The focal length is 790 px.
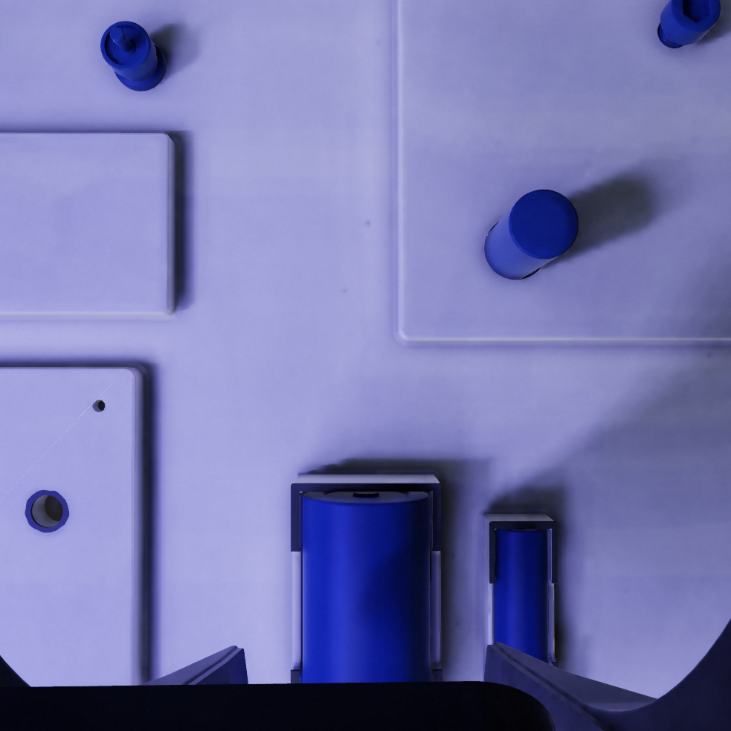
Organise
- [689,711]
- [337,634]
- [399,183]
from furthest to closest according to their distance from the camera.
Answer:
1. [399,183]
2. [337,634]
3. [689,711]

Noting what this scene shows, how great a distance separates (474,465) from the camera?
22.6cm

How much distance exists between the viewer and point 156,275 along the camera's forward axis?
0.218m

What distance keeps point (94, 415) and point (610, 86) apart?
0.547ft

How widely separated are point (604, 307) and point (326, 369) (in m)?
0.079

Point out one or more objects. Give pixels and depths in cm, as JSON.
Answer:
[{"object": "blue cylinder", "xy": [509, 242], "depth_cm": 18.1}]

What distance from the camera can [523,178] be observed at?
0.700ft

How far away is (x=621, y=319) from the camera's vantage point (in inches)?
8.38

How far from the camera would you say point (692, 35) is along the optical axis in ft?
0.660

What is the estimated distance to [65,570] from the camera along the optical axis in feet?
0.712

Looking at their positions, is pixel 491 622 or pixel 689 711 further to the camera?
pixel 491 622

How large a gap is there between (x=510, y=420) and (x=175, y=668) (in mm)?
118

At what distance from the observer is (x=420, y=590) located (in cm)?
19.9

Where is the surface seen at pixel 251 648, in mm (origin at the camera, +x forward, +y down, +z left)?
(225, 80, 32)

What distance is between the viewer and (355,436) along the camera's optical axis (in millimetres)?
226

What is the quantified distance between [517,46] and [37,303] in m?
0.149

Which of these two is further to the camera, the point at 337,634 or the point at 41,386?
the point at 41,386

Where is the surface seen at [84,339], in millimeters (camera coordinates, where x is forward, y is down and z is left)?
(226, -7, 80)
